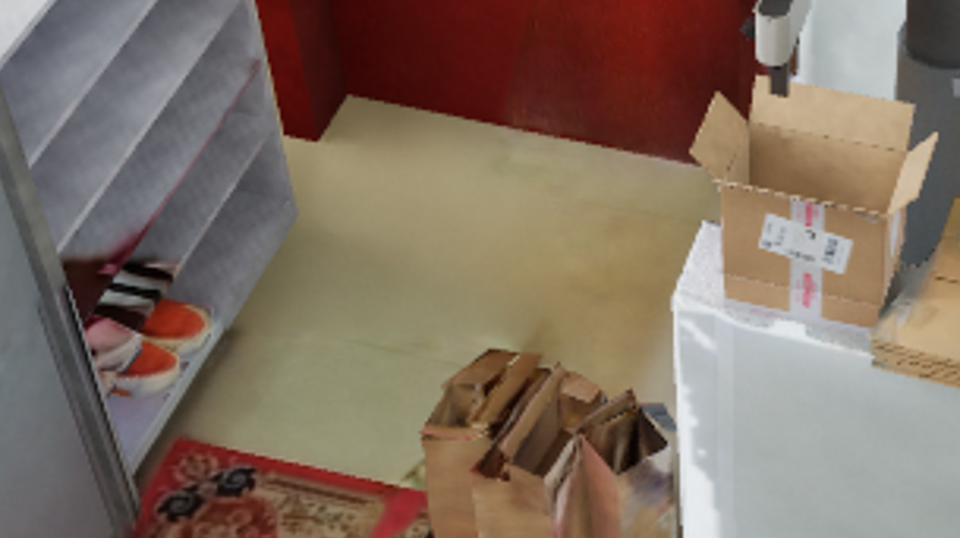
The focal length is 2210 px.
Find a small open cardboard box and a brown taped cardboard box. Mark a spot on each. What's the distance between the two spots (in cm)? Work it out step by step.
Small open cardboard box: at (643, 470), depth ≈ 370.1 cm
Brown taped cardboard box: at (779, 237), depth ≈ 319.0 cm
Difference across the image ≈ 45.0 cm
Depth difference = 370.1 − 319.0 = 51.1 cm
Distance = √(difference across the image² + depth difference²) = √(45.0² + 51.1²) = 68.1 cm
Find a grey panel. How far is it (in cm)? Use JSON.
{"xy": [96, 416], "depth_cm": 378.9}
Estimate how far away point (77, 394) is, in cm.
375.3
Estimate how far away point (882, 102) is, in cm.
318.4
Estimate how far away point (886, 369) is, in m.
3.24
